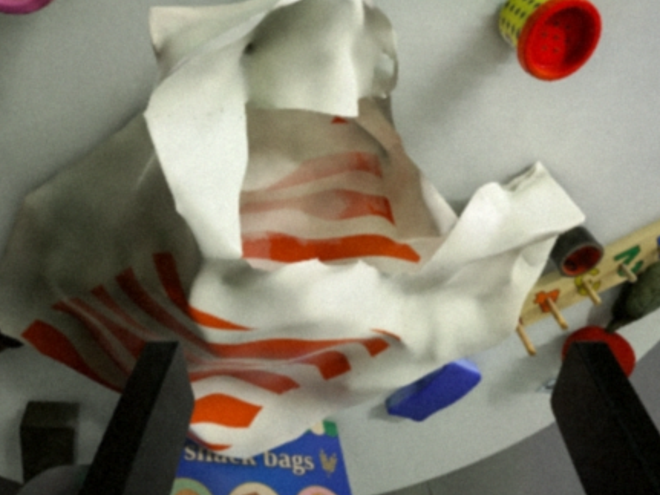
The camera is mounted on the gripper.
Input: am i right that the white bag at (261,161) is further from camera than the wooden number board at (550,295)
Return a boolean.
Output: false
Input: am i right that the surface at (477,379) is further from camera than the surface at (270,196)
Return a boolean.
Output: true
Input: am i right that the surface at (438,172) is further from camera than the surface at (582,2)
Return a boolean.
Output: true
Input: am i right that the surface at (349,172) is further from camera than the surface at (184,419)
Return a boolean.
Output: true
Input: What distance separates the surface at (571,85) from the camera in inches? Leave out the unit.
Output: 15.5
